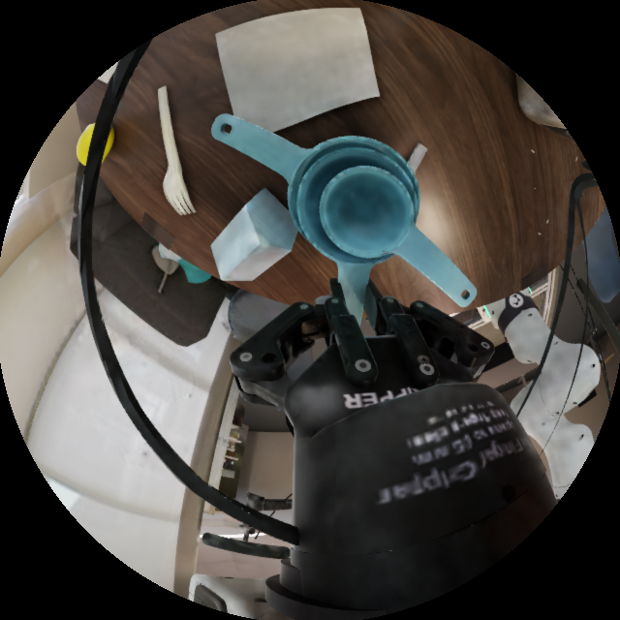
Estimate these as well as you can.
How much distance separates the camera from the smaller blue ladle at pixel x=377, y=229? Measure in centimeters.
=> Around 15cm.
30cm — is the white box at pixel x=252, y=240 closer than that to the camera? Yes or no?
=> Yes.
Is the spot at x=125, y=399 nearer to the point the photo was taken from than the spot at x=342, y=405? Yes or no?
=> Yes.
